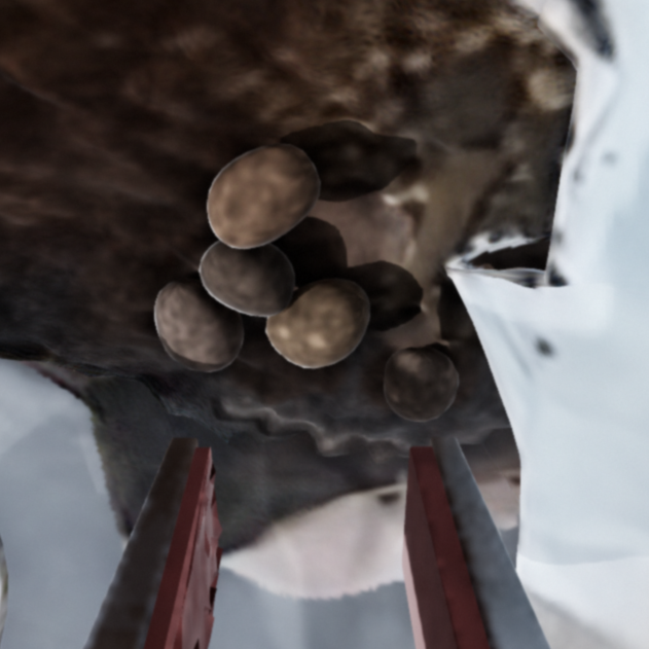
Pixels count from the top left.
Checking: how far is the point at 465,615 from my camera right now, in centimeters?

Around 7.1 centimeters.

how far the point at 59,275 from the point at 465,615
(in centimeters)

The distance is about 8.2 centimeters.

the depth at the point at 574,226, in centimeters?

Depth: 10.2 centimeters.

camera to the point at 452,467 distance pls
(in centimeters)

The camera is 9.3 centimeters from the point at 452,467.

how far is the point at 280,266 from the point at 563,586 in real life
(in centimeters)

Roughly 6.4 centimeters in a straight line.

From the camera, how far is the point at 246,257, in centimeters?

I'd say 11.2 centimeters.

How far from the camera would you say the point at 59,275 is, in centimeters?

Looks like 11.8 centimeters.

